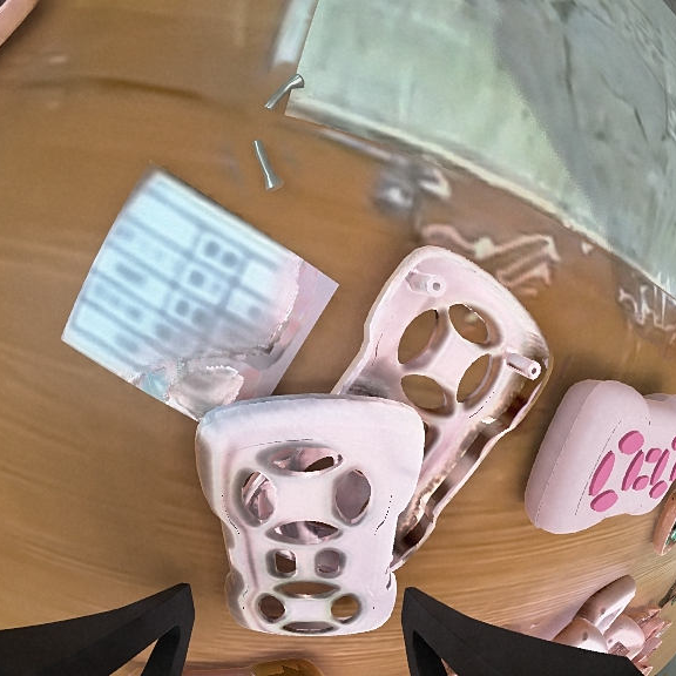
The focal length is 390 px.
The lateral move that lines the hand up with the pale pink housing seen at (540, 468) is 3.1 inches to the right.
The side offset from the fingertips to the surface at (592, 595) works out to 7.0 inches to the right.
In the pointing direction, the distance still to close between the jaws and the pale pink housing seen at (540, 468) is 0.3 inches.
To line the gripper up with the surface at (670, 258), it needs to move 5.9 inches to the right.
